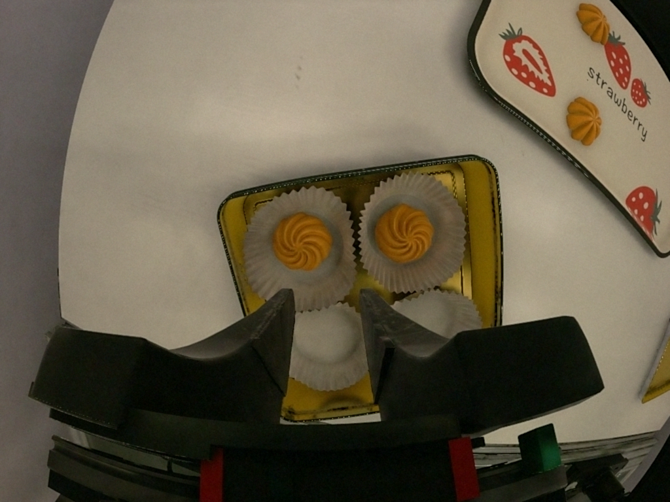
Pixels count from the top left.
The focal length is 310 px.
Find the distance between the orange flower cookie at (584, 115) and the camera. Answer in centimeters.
Roughly 18.6 cm.

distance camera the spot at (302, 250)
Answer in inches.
It's 8.3 in away.

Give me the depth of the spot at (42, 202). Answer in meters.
Roughly 0.232 m.

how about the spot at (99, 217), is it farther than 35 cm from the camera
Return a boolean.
false

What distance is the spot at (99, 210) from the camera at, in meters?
Its depth is about 0.227 m.

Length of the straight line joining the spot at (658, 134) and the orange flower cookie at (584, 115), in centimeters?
Estimated: 15.6 cm.

